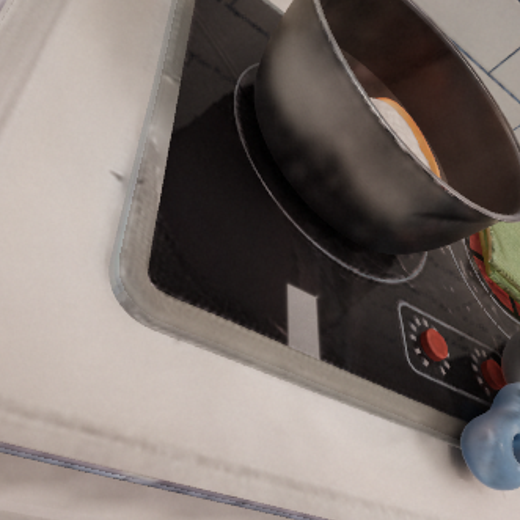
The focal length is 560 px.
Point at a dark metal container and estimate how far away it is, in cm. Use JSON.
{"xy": [340, 5], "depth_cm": 22.8}
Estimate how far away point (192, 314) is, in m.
0.142
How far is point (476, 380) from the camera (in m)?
0.216
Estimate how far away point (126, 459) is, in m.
0.118
